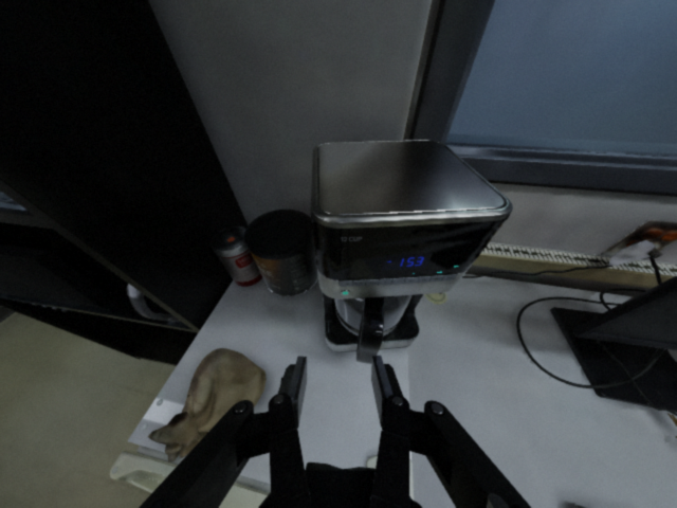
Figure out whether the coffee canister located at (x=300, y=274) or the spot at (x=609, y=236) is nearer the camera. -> The coffee canister located at (x=300, y=274), I think.
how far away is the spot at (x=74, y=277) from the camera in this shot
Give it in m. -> Its depth is about 0.617m.
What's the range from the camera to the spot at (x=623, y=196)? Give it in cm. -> That's 49.6cm.
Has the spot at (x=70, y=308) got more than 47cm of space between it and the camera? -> Yes
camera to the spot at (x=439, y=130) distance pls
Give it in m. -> Its depth is about 0.458m.
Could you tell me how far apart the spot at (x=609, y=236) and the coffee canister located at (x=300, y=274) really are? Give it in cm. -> Straight line: 87.6cm.
